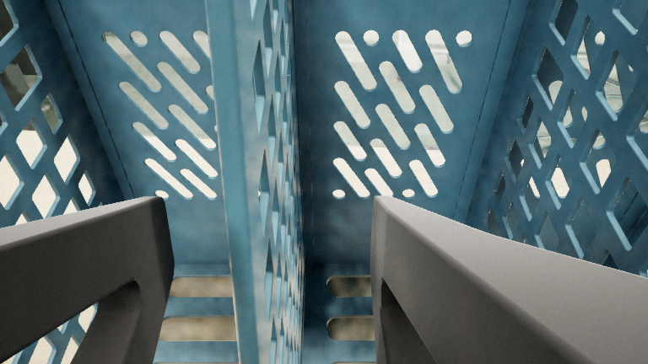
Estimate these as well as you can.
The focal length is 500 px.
How far laterally do the gripper fingers have to travel to be aligned with the spot at pixel (484, 64)? Say it as you would aloud. sixty-eight millimetres right
Needed: the hand-frame displacement taking the fingertips to the spot at pixel (197, 258). Say it as you would aloud. fifty-nine millimetres left, one hundred ten millimetres down, one hundred forty-nine millimetres forward
Along the gripper's pointing direction, how far is the fingertip plane from the spot at pixel (315, 56)? Say it as you would aloud. one hundred thirteen millimetres
What's the planar correction from the current tool axis to the spot at pixel (315, 56)? Say it as you would aloud. six millimetres right, four millimetres up
Please report the distance between the lens and the spot at pixel (484, 64). Say it as you would aloud. one hundred eighty-three millimetres
